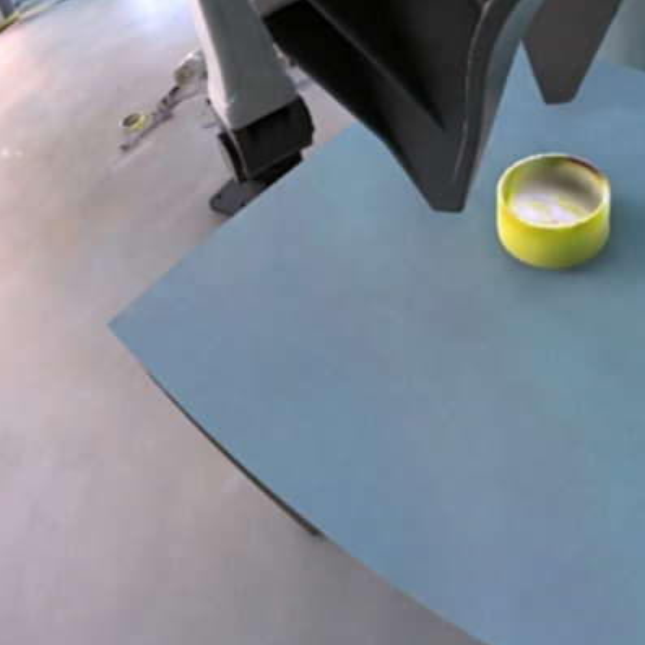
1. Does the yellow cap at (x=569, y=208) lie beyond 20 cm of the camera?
no
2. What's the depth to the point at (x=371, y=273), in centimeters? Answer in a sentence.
The depth is 17.9 cm.
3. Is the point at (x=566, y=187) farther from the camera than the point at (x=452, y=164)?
yes
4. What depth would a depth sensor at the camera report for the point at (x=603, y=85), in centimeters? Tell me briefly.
Around 20.8 cm.
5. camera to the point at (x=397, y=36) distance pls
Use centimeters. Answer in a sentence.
The camera is 10.9 cm from the point at (x=397, y=36).
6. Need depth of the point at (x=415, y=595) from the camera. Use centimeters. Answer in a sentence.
I'd estimate 11.8 cm.
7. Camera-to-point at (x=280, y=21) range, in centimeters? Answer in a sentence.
The camera is 11.6 cm from the point at (x=280, y=21).
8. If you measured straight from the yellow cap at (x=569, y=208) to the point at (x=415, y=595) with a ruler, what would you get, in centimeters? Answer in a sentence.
The distance is about 13.2 cm.
